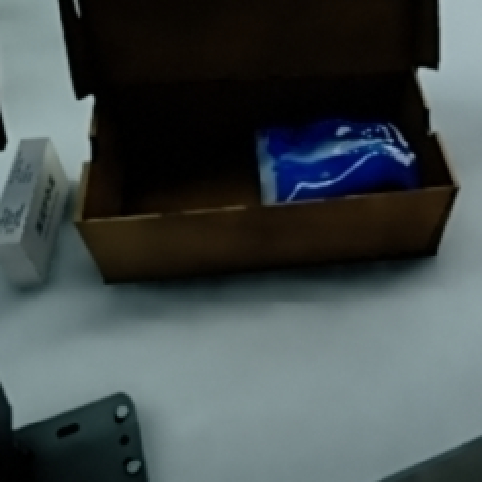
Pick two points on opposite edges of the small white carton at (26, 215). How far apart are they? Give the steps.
Actual span: about 13.2 cm
Endpoints: (11, 282), (45, 136)
Span in pixels = sqrt((45 - 11)^2 + (282 - 136)^2) = 150 px
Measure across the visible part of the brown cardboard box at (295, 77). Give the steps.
Actual span: about 32.4 cm
Endpoints: (74, 93), (438, 67)
Span in pixels = sqrt((438 - 74)^2 + (93 - 67)^2) = 365 px
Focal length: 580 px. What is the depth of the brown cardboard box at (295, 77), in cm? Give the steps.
Distance from the camera = focal length * actual span / span in pixels = 580 * 32.4 / 365 = 51.5 cm
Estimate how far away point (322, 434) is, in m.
0.41
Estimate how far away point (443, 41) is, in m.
0.72
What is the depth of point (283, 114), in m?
0.57
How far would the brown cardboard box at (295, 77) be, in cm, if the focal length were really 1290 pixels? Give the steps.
Distance from the camera = focal length * actual span / span in pixels = 1290 * 32.4 / 365 = 114.5 cm
